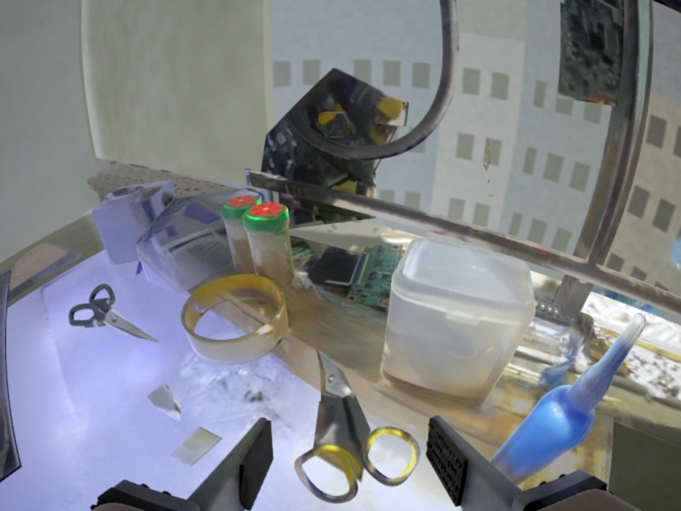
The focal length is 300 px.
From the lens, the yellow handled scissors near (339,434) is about 146 mm away.
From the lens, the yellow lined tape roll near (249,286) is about 263 mm away.
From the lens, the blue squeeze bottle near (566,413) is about 86 mm away.
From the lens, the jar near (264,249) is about 244 mm away.
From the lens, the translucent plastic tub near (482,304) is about 134 mm away.
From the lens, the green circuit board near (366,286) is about 257 mm away.
